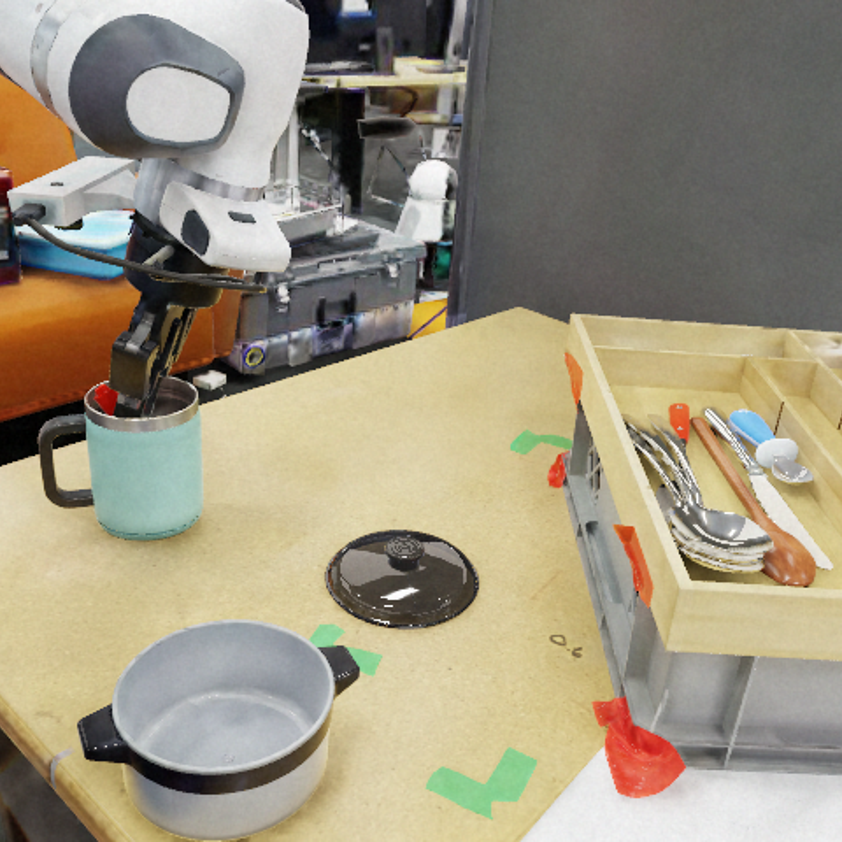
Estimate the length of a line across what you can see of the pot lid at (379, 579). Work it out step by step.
Physical span ≈ 12.2 cm
Edge pixels: (324, 579), (478, 579)
Span in the image = 478 − 324 = 154 px
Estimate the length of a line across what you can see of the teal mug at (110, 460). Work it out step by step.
Physical span ≈ 12.4 cm
Edge pixels: (40, 463), (201, 457)
Span in the image = √((201 − 40)² + (463 − 457)²) = 161 px
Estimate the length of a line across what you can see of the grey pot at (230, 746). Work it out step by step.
Physical span ≈ 13.4 cm
Edge pixels: (147, 646), (313, 793)
Span in the image = √((313 − 147)² + (793 − 646)²) = 222 px
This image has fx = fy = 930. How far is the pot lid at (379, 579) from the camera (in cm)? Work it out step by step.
Distance from the camera = focal length × physical span / span in the image = 930 × 12.2 / 154 = 73.7 cm
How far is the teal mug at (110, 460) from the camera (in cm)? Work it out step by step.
Distance from the camera = focal length × physical span / span in the image = 930 × 12.4 / 161 = 71.6 cm
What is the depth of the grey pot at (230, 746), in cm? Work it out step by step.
Distance from the camera = focal length × physical span / span in the image = 930 × 13.4 / 222 = 56.1 cm
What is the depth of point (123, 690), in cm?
53.9
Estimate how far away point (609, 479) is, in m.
0.68
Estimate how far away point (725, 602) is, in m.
0.51
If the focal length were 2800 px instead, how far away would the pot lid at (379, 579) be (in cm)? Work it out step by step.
Distance from the camera = focal length × physical span / span in the image = 2800 × 12.2 / 154 = 221.8 cm
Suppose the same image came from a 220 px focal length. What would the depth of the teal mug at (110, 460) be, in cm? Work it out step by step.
Distance from the camera = focal length × physical span / span in the image = 220 × 12.4 / 161 = 16.9 cm
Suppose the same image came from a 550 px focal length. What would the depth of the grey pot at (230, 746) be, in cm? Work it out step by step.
Distance from the camera = focal length × physical span / span in the image = 550 × 13.4 / 222 = 33.2 cm
